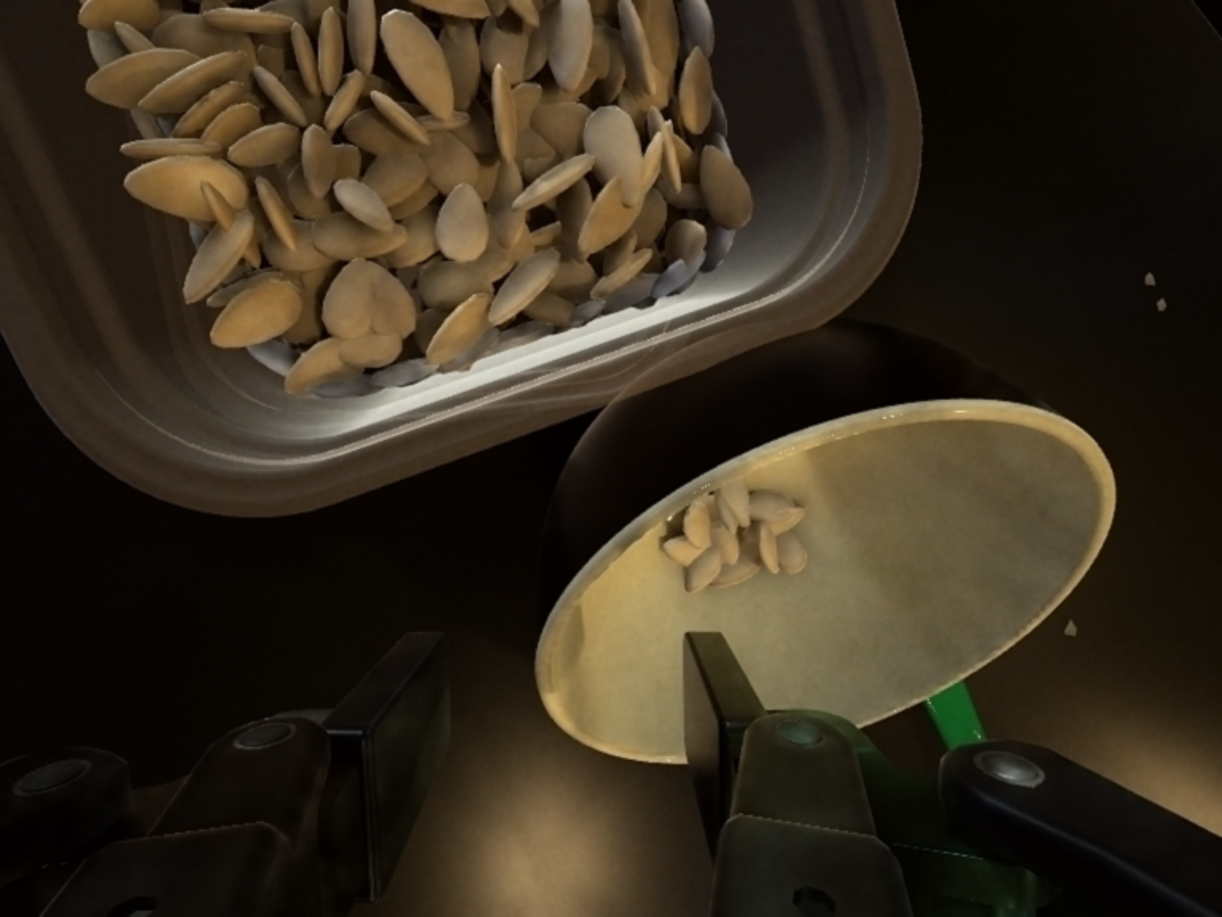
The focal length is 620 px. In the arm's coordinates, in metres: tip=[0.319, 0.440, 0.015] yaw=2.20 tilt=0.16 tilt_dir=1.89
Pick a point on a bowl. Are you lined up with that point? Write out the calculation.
Bowl: at (960, 500)
Spot straight below the gripper: (561, 649)
Gap right in the picture ≈ 0.094 m
Gap up in the picture ≈ 0.027 m
Picture right, in the arm's axes = (cos(yaw), sin(yaw)) = (cos(2.20), sin(2.20)) = (-0.589, 0.808)
Picture up, in the arm's axes = (-sin(yaw), cos(yaw)) = (-0.808, -0.589)
Move = gap right * picture right + gap up * picture up = 0.094 * (-0.589, 0.808) + 0.027 * (-0.808, -0.589) = (-0.077, 0.060) m
New position = tip + move = (0.319, 0.440) + (-0.077, 0.060) = (0.242, 0.500) m
Distance to move = sqrt((-0.077)^2 + 0.060^2) = 0.098 m
Lined up (within 0.02 m)? 0.098 >= 0.02, so no
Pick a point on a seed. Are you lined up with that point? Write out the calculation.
Seed: at (425, 72)
Spot straight below the gripper: (561, 649)
Gap right in the picture ≈ -0.023 m
Gap up in the picture ≈ 0.111 m
Picture right, in the arm's axes = (cos(yaw), sin(yaw)) = (cos(2.20), sin(2.20)) = (-0.589, 0.808)
Picture up, in the arm's axes = (-sin(yaw), cos(yaw)) = (-0.808, -0.589)
Move = gap right * picture right + gap up * picture up = -0.023 * (-0.589, 0.808) + 0.111 * (-0.808, -0.589) = (-0.076, -0.084) m
New position = tip + move = (0.319, 0.440) + (-0.076, -0.084) = (0.243, 0.356) m
Distance to move = sqrt((-0.076)^2 + (-0.084)^2) = 0.113 m
Lined up (within 0.02 m)? 0.113 >= 0.02, so no
